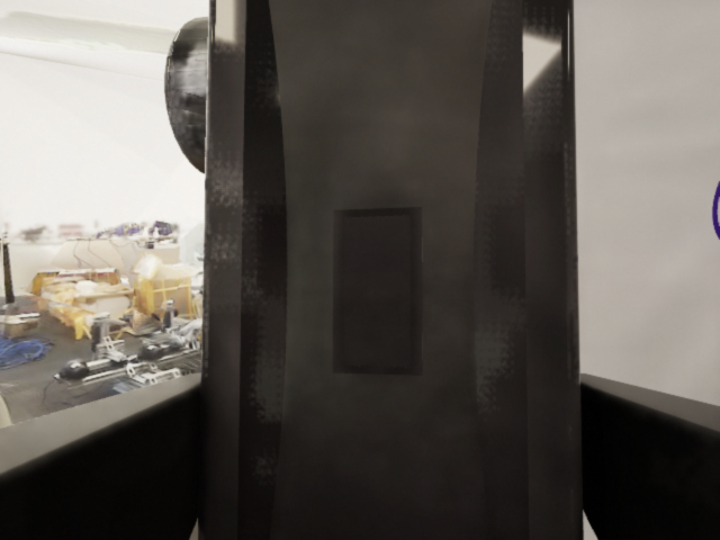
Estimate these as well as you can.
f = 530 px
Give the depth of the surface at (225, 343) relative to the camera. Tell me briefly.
Estimated at 70 mm.
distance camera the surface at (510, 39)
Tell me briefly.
Somewhere near 65 mm.
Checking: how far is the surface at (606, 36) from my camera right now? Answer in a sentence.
It's 168 mm away.
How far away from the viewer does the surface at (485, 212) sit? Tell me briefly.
Looks like 65 mm.
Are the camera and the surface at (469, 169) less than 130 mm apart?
yes
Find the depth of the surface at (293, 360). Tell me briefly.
Approximately 69 mm.
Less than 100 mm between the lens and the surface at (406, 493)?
yes
